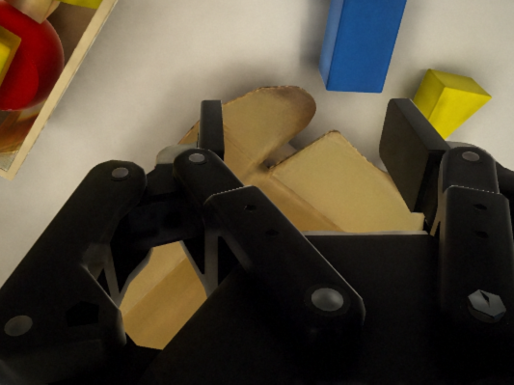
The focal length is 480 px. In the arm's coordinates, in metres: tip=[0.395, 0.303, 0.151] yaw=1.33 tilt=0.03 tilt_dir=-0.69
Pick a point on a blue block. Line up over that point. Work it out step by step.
Blue block: at (371, 34)
Spot straight below the gripper: (272, 23)
Offset right in the image ~ 0.044 m
Offset up in the image ~ 0.004 m
Image right, in the arm's axes = (cos(yaw), sin(yaw)) = (cos(1.33), sin(1.33)) = (0.238, 0.971)
Image up, in the arm's axes = (-sin(yaw), cos(yaw)) = (-0.971, 0.238)
Move = offset right * image right + offset up * image up = 0.044 * (0.238, 0.971) + 0.004 * (-0.971, 0.238) = (0.007, 0.044) m
Target = tip + move = (0.395, 0.303) + (0.007, 0.044) = (0.402, 0.347) m
Length of the move = sqrt(0.007**2 + 0.044**2) = 0.045 m
Already lined up (within 0.02 m)? 0.045 >= 0.02, so no
